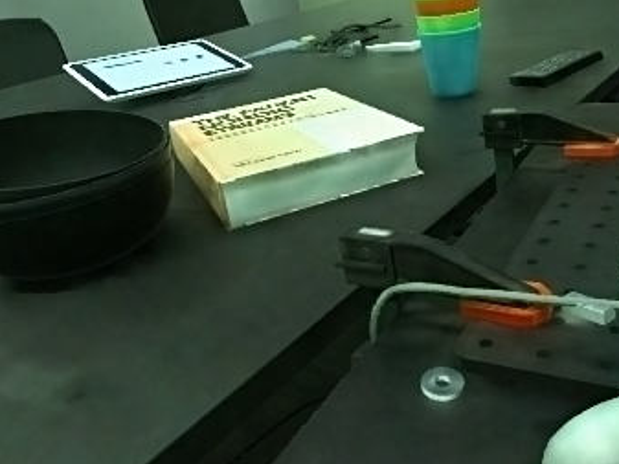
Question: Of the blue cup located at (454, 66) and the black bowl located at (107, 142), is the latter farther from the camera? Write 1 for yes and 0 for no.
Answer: 0

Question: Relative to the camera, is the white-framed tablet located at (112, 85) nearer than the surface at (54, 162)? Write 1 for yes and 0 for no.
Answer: 0

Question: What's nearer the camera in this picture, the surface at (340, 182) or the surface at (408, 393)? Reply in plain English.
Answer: The surface at (408, 393) is nearer.

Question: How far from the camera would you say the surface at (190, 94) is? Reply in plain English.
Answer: Close to 105.2 centimetres.

